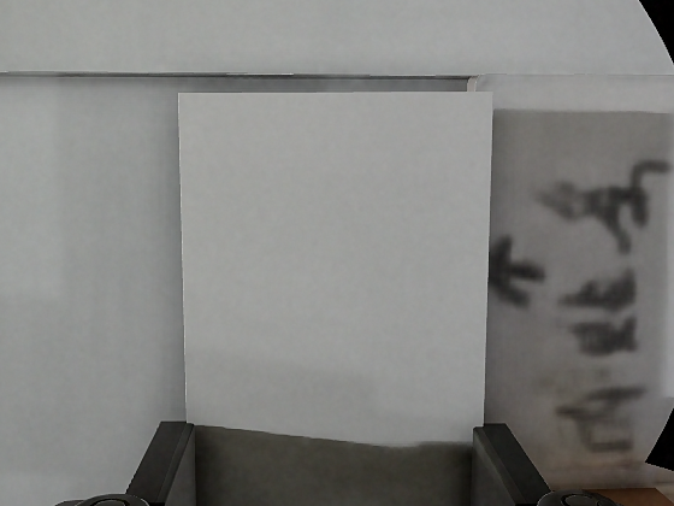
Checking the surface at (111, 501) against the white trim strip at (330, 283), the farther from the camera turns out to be the white trim strip at (330, 283).
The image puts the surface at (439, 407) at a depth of 167 mm.
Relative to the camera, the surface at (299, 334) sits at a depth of 164 mm.
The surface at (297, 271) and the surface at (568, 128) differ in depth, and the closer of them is the surface at (297, 271).
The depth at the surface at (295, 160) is 159 mm.
